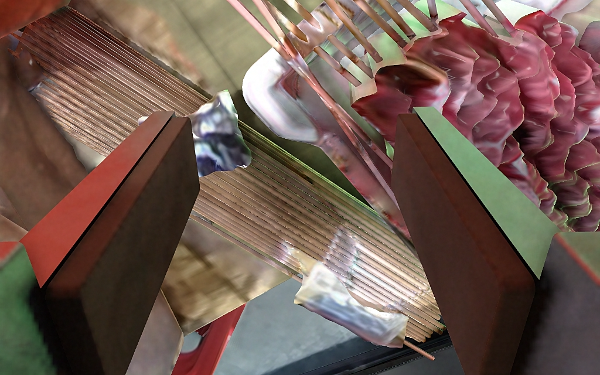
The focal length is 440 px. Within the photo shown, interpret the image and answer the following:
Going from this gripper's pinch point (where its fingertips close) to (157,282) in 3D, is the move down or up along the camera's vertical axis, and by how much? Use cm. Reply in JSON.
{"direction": "down", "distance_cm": 1.9}

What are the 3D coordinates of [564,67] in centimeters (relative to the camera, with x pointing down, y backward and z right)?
(-5.5, -20.0, 12.0)

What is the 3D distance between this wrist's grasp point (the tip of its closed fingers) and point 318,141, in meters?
0.139

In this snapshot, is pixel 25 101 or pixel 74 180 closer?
pixel 25 101

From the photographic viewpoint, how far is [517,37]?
0.182 meters

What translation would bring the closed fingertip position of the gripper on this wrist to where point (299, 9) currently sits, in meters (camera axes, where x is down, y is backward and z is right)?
(-0.062, -0.087, 0.001)

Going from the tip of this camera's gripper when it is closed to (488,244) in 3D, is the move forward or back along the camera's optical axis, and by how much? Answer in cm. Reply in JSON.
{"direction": "back", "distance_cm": 3.9}

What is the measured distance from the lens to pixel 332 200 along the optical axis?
0.859 ft

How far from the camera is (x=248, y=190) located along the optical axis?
0.841ft

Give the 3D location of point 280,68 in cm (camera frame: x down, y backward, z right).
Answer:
(-5.0, -18.4, -0.8)

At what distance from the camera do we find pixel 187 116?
0.226m

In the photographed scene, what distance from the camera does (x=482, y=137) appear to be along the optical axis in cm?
18.7

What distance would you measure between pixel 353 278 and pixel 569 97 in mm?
157

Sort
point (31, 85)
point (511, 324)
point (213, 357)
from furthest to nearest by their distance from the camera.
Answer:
point (213, 357)
point (31, 85)
point (511, 324)

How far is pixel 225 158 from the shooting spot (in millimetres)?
235

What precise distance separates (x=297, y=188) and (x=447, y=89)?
0.113 m

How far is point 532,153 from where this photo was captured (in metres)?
0.208

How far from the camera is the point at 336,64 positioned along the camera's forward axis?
0.186m

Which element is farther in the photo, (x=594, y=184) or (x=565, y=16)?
(x=594, y=184)

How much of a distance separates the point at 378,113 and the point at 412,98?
14 millimetres

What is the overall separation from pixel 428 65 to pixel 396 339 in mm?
209

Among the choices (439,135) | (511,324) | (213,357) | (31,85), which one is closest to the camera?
(511,324)

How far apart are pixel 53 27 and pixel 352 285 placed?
0.223m

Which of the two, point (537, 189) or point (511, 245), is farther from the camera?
point (537, 189)

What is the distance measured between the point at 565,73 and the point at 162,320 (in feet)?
0.961

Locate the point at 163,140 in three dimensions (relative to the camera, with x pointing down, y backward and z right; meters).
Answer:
(-0.007, -0.069, -0.021)

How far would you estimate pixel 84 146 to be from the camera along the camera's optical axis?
0.842 feet
